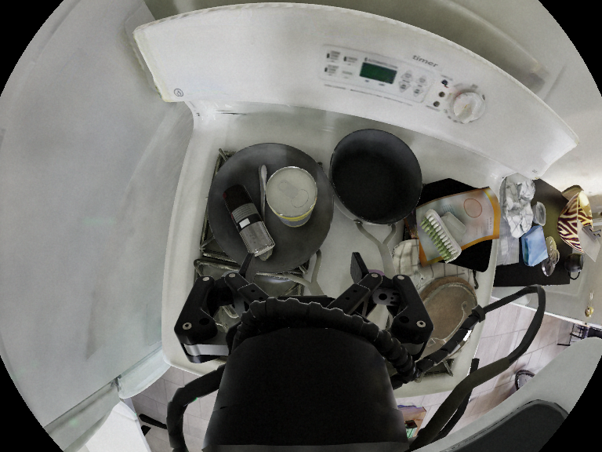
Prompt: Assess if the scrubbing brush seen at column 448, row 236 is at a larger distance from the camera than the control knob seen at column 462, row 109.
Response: yes

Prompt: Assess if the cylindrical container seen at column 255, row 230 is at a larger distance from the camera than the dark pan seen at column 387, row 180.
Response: no

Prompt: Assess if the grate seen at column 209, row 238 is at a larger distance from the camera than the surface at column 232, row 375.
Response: yes

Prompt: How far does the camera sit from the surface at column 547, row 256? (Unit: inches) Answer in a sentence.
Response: In camera coordinates, the surface at column 547, row 256 has a depth of 20.3 in.

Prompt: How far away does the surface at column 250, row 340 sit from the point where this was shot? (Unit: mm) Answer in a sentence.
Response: In this image, the depth of the surface at column 250, row 340 is roughly 77 mm.

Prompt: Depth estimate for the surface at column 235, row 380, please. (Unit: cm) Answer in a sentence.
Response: The surface at column 235, row 380 sits 6.1 cm from the camera.

